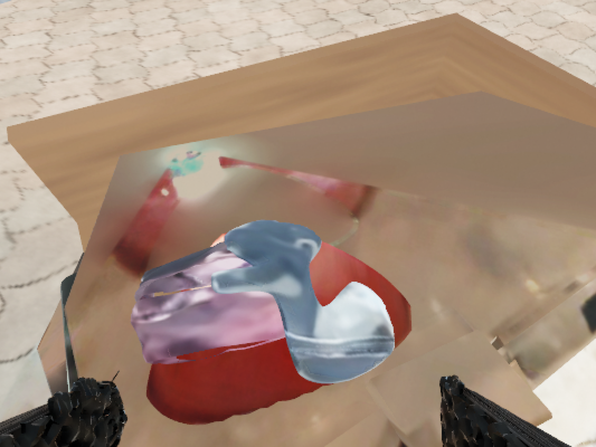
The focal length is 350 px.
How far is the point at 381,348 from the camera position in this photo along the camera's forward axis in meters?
0.213

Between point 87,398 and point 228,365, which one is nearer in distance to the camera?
point 87,398

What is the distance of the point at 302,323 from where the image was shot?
0.709 feet

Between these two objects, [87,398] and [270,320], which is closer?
[87,398]

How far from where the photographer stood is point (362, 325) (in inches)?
8.72

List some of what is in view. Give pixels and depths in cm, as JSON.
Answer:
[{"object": "purple rag", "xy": [183, 312], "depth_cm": 21.9}]

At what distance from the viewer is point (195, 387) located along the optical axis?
8.62 inches

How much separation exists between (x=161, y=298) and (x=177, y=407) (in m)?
0.065

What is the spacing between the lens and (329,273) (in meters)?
0.272

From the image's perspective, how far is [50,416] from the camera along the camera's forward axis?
2.66 inches

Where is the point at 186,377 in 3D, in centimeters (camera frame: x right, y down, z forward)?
(-7.0, 9.7, 22.3)

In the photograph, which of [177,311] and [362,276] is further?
[362,276]

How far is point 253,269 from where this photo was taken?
0.231 metres

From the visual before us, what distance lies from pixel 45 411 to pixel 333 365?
159 mm

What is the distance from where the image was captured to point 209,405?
0.700 feet

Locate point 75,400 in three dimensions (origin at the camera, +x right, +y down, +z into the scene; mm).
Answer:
(-45, 36, 73)

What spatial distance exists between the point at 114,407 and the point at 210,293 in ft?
0.454

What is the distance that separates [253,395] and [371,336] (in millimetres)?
81
